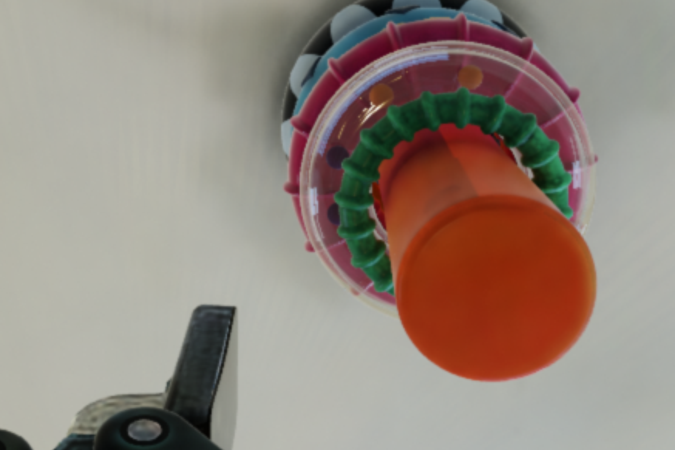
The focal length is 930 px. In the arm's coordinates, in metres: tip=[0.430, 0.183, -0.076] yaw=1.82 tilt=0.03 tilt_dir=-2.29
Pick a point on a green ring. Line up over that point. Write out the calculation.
Green ring: at (485, 116)
Spot straight below the gripper: (465, 291)
Error right in the image ≈ 0.011 m
Error up in the image ≈ 0.024 m
Image right, in the arm's axes = (cos(yaw), sin(yaw)) = (cos(1.82), sin(1.82)) = (-0.247, 0.969)
Image up, in the arm's axes = (-sin(yaw), cos(yaw)) = (-0.969, -0.247)
Move = error right × image right + error up × image up = 0.011 × (-0.247, 0.969) + 0.024 × (-0.969, -0.247) = (-0.026, 0.005) m
Goal = tip + move = (0.430, 0.183) + (-0.026, 0.005) = (0.404, 0.188) m
Length of the move = √((-0.026)² + 0.005²) = 0.026 m
Already lined up (within 0.02 m)? 0.026 ≥ 0.02, so no
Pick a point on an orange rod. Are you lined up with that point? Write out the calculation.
Orange rod: at (465, 237)
Spot straight below the gripper: (465, 291)
Error right in the image ≈ -0.001 m
Error up in the image ≈ 0.012 m
Image right, in the arm's axes = (cos(yaw), sin(yaw)) = (cos(1.82), sin(1.82)) = (-0.247, 0.969)
Image up, in the arm's axes = (-sin(yaw), cos(yaw)) = (-0.969, -0.247)
Move = error right × image right + error up × image up = -0.001 × (-0.247, 0.969) + 0.012 × (-0.969, -0.247) = (-0.011, -0.004) m
Goal = tip + move = (0.430, 0.183) + (-0.011, -0.004) = (0.419, 0.179) m
Length of the move = √((-0.011)² + (-0.004)²) = 0.012 m
Lined up (within 0.02 m)? 0.012 < 0.02, so yes
